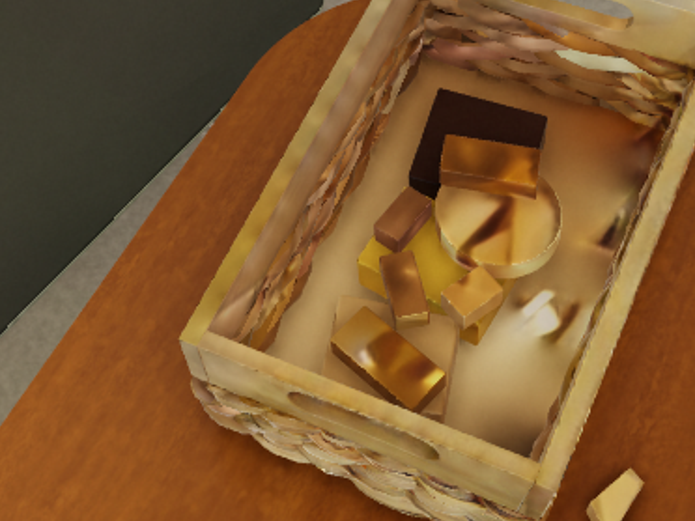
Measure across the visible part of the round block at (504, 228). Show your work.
Actual span ≈ 7.1 cm
Opposite edges: (437, 235), (562, 223)
Span in the image = √((562 − 437)² + (235 − 223)²) = 126 px
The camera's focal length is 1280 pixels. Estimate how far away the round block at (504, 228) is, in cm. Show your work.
Depth = focal length × actual span / span in the image = 1280 × 7.1 / 126 = 72.1 cm
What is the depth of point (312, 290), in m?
0.77
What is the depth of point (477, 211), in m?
0.73
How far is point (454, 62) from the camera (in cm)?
83.8
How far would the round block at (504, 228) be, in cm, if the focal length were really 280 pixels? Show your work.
Depth = focal length × actual span / span in the image = 280 × 7.1 / 126 = 15.8 cm
